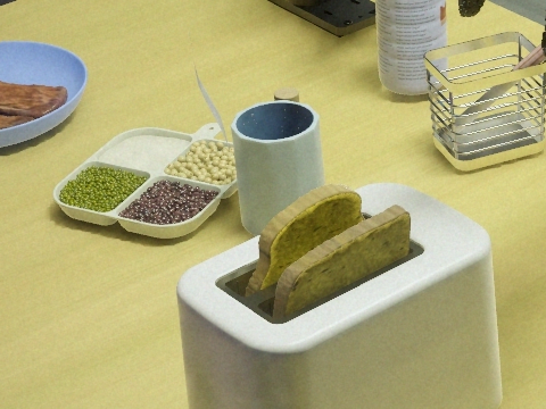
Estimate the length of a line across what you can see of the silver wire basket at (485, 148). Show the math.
True size: about 12.6 cm
Edge pixels: (482, 37), (498, 162)
Size in the image = sqrt((498 - 482)^2 + (162 - 37)^2) = 126 px
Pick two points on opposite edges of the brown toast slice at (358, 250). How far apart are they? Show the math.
True size: about 11.9 cm
Edge pixels: (275, 295), (410, 224)
Size in the image = sqrt((410 - 275)^2 + (295 - 224)^2) = 153 px
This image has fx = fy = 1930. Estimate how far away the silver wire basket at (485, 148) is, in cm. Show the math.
Distance from the camera = focal length * true size / size in the image = 1930 * 12.6 / 126 = 193.0 cm
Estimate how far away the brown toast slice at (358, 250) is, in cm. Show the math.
Distance from the camera = focal length * true size / size in the image = 1930 * 11.9 / 153 = 150.1 cm
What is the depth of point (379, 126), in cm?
197.7
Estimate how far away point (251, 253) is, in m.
1.47
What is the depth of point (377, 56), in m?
2.12
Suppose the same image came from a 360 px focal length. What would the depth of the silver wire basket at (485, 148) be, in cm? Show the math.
Distance from the camera = focal length * true size / size in the image = 360 * 12.6 / 126 = 36.0 cm
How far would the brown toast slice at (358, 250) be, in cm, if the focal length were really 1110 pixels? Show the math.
Distance from the camera = focal length * true size / size in the image = 1110 * 11.9 / 153 = 86.3 cm
